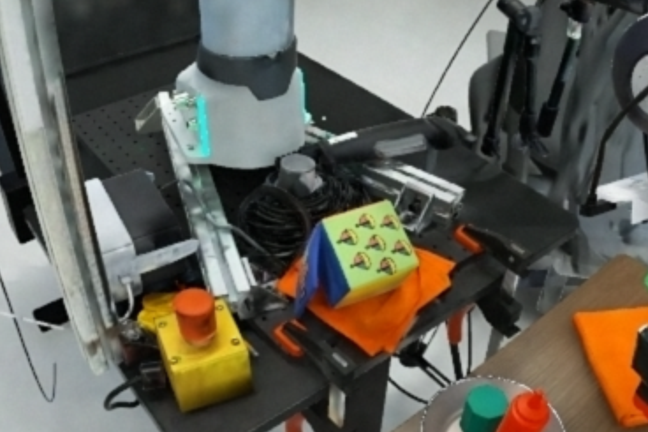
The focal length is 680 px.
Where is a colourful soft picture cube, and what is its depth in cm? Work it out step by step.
Position in the image: (367, 247)
Edges: (297, 274), (406, 238)
Apparent size = sqrt((406 - 297)**2 + (274 - 238)**2) = 115 px
Actual size ~ 11.4 cm
Depth = focal length * actual size / apparent size = 680 * 11.4 / 115 = 67.4 cm
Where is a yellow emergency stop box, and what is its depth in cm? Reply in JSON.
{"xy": [191, 332], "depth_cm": 57.5}
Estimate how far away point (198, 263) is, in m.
0.742
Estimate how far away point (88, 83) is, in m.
1.096
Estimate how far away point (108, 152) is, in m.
0.905
